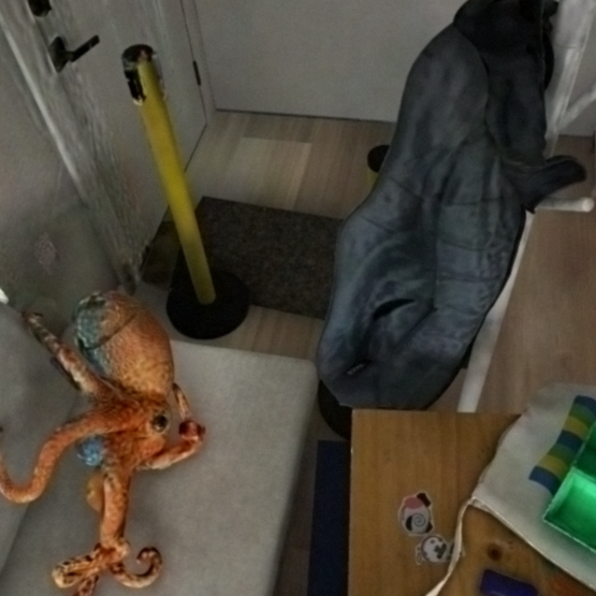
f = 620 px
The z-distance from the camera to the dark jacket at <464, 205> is 0.77 m.
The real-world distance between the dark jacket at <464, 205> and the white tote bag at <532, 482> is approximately 0.38 m.
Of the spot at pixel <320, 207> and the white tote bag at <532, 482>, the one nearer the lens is the white tote bag at <532, 482>.
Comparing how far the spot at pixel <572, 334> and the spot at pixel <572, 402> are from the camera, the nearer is the spot at pixel <572, 402>.
